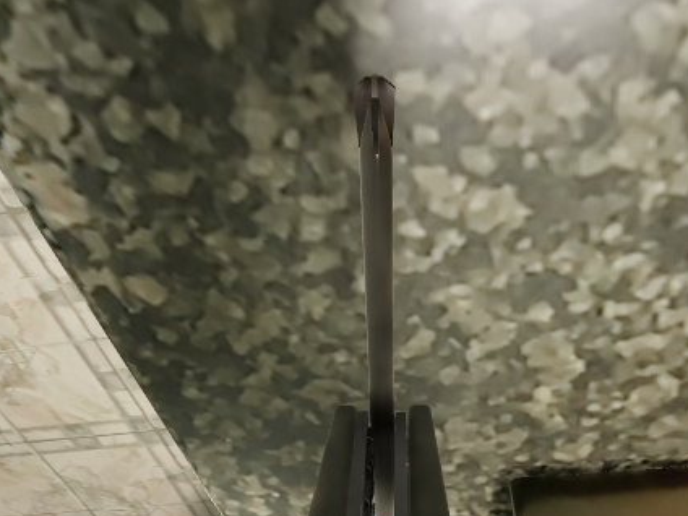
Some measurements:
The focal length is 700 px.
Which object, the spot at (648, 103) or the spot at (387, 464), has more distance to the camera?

spot at (648, 103)

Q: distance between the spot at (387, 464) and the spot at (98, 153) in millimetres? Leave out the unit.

139

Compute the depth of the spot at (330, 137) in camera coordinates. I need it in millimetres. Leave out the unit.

208

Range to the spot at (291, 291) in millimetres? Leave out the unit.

250

